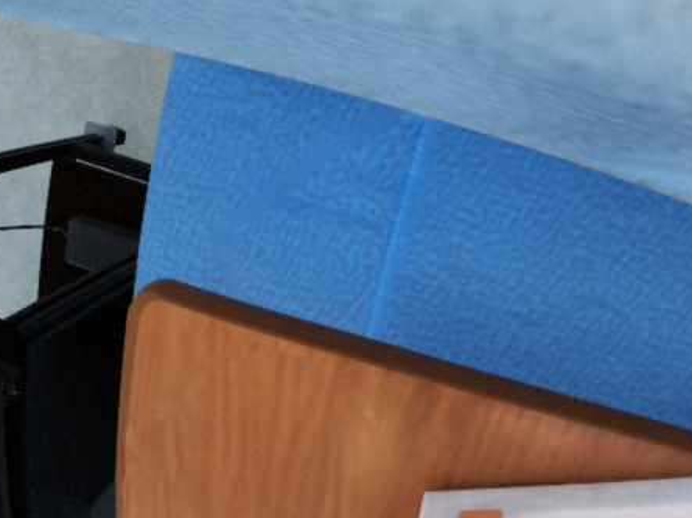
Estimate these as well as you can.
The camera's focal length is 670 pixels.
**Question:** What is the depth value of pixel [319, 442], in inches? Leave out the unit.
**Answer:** 10.8

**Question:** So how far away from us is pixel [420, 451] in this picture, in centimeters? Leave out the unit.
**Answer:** 26.5

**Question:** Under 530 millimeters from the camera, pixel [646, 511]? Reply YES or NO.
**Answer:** YES

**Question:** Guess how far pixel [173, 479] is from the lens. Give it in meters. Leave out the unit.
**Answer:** 0.300

